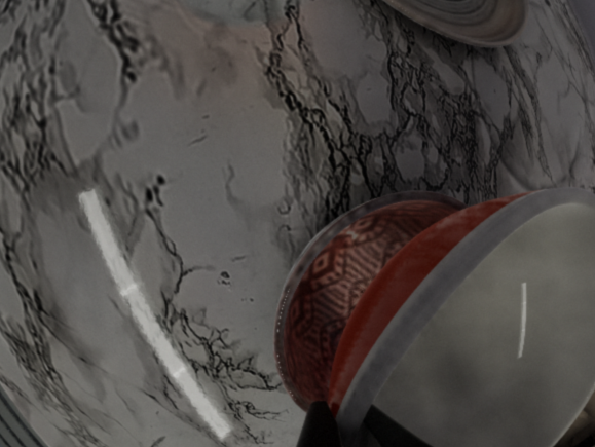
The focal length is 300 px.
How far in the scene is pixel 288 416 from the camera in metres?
0.184

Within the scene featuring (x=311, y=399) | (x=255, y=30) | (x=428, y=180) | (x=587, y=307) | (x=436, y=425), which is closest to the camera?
(x=587, y=307)

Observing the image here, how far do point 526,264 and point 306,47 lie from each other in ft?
0.520

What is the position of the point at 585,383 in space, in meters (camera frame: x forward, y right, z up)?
(0.071, 0.116, -0.065)

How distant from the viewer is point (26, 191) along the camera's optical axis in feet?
0.447

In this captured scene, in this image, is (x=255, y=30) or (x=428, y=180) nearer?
(x=255, y=30)

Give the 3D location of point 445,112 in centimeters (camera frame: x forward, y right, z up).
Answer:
(17.7, 9.9, 7.3)

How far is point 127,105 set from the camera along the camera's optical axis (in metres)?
0.144

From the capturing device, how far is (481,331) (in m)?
0.111

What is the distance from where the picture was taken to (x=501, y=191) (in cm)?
19.3

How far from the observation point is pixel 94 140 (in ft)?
0.467

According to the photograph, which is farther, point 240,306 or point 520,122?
point 520,122

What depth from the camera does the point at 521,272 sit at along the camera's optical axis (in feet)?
0.328

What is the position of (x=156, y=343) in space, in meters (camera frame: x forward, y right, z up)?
(0.162, -0.086, -0.074)

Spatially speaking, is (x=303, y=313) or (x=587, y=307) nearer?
(x=587, y=307)

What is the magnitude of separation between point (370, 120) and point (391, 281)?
12.9cm

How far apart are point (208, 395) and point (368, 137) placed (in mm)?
191

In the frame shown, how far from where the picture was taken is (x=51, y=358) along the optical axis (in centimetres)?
15.0

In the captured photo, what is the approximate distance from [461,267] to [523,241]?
0.237 ft

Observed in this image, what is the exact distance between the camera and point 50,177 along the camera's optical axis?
0.457 ft

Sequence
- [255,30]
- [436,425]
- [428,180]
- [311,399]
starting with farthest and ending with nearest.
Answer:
[428,180], [255,30], [311,399], [436,425]

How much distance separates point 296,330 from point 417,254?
0.101 metres

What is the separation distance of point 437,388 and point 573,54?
0.369 meters
